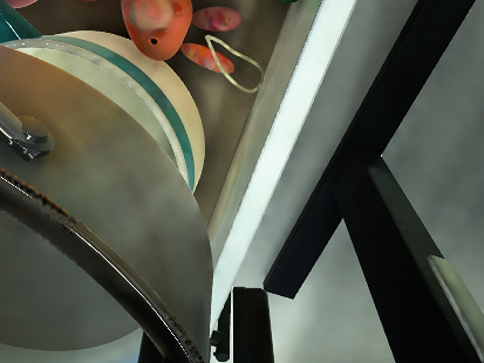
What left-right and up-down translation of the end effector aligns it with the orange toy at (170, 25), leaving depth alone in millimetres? left: 26 mm, up: 35 mm
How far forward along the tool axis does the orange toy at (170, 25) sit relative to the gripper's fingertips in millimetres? about 147 mm
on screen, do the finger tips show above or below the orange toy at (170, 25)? below
